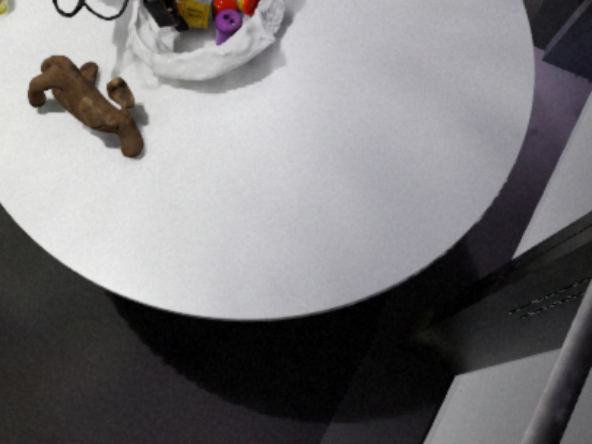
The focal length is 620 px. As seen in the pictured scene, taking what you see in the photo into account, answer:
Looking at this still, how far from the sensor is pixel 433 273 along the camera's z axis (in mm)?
1763

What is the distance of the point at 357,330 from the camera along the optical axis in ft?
5.561

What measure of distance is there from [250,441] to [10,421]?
0.625 meters

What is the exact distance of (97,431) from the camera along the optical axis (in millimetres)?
1521

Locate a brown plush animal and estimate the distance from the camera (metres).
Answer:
(65, 82), 0.938 metres

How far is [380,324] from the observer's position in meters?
1.694

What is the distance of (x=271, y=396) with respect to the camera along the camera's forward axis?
160.7 centimetres

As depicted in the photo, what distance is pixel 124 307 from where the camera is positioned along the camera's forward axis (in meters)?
1.638

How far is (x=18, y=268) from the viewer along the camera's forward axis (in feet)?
5.371

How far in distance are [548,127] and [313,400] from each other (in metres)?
1.076

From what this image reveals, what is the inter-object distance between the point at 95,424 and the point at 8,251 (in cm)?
54.1

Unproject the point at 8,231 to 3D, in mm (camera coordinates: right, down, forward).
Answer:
(-813, 26, 1668)

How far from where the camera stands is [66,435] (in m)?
1.507

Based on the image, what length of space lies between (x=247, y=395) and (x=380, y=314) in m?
0.421

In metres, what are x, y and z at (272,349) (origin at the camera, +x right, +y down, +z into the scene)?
(-0.064, 0.345, 1.649)
